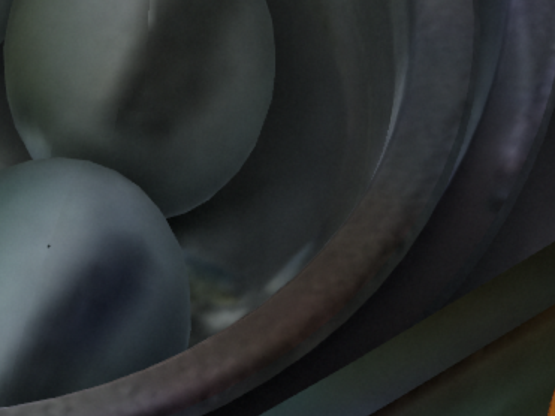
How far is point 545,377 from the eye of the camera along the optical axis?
0.528 m

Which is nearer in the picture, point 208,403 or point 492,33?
point 208,403

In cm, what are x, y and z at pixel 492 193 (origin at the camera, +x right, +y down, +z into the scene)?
(3.1, -0.2, 54.8)

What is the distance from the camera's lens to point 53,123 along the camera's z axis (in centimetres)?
57.8

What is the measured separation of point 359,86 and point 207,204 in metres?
0.035

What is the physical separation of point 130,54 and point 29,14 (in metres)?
0.021

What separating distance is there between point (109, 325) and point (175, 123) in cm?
4.3

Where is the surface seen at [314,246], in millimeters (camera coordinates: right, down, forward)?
(6, 6, 591)

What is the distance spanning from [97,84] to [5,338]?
5.1 cm

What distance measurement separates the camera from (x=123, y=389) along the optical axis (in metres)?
0.514

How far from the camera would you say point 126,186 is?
1.843 ft

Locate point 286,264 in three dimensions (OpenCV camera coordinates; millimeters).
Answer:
(1, 9, 595)

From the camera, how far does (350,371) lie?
51.1cm

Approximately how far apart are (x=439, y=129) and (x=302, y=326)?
0.136 ft

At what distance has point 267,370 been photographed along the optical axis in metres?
0.519

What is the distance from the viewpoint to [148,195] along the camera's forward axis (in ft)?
1.899

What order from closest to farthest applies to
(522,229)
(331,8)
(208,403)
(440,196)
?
(208,403), (440,196), (331,8), (522,229)

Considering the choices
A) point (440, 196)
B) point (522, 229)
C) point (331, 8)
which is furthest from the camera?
point (522, 229)

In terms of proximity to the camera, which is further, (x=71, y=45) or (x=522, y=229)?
(x=522, y=229)

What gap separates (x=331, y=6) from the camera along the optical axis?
600 millimetres

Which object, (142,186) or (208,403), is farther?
(142,186)

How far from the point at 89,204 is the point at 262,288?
0.052 meters

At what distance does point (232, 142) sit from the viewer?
58.1cm
